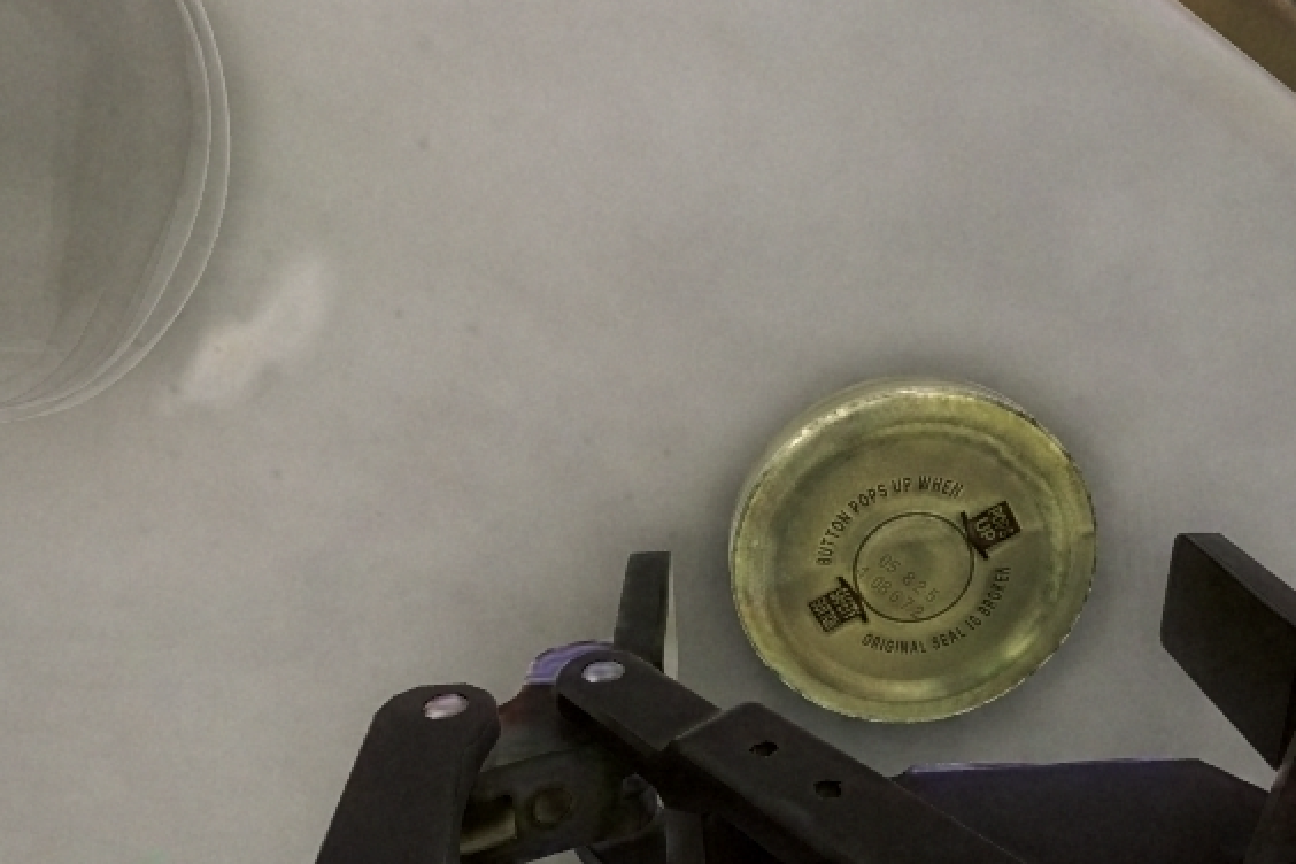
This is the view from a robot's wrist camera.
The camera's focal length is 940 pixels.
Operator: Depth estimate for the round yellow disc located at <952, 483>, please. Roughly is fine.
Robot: Approximately 16 cm.
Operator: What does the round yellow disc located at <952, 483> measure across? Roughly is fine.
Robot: Around 7 cm, I'd say.
